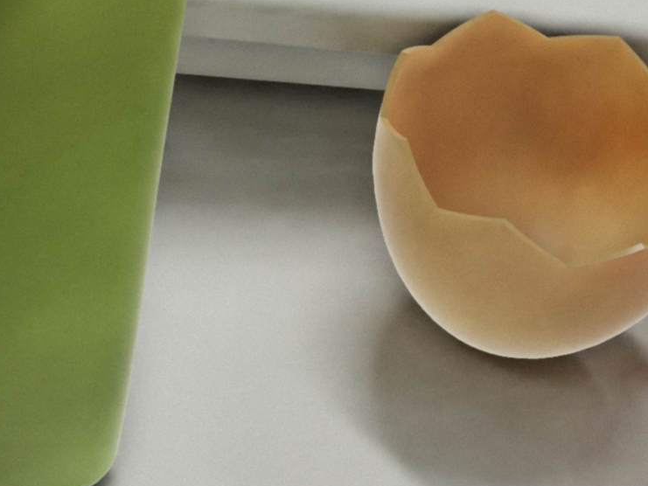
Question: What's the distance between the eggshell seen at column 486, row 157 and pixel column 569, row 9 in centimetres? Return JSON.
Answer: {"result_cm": 2.3}

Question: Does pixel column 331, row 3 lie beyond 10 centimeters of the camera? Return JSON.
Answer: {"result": true}

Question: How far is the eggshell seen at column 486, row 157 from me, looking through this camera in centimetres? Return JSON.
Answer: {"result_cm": 27.6}

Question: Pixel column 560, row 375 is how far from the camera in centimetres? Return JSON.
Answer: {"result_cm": 26.9}

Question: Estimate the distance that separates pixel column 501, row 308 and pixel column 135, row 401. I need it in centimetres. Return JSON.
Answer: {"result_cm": 4.5}

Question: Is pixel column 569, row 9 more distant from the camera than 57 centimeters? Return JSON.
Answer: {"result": false}

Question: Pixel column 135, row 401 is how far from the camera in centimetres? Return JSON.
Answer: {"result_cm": 25.0}

